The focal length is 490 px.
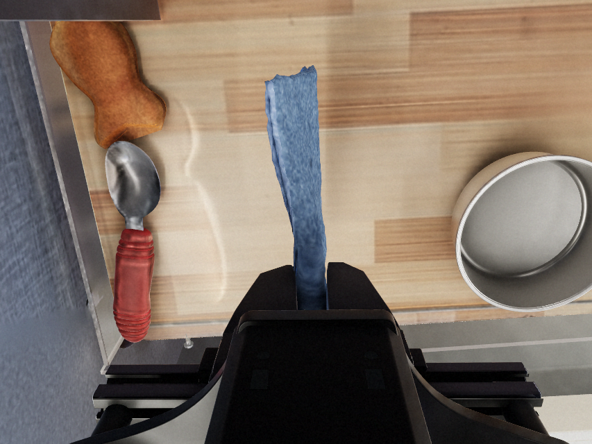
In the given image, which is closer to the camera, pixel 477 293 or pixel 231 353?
pixel 231 353

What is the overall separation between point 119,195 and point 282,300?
20.3 cm

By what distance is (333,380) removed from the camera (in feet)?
0.23

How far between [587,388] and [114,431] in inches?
25.53

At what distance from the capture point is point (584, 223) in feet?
1.01

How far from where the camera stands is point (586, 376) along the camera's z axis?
1.895 feet

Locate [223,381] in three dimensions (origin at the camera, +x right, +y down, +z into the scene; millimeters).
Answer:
(-11, 24, 72)

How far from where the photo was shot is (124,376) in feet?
0.38

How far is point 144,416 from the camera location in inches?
4.57

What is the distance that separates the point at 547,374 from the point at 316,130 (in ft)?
1.79

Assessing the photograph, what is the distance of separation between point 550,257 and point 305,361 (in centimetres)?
29.7

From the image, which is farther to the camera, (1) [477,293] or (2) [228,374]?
(1) [477,293]

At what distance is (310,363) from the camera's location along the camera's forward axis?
73 millimetres

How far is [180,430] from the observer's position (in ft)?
0.30

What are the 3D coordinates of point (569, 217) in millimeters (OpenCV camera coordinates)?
(175, -3, 307)

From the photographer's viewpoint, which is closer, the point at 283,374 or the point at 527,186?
the point at 283,374

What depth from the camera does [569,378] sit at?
0.58 m
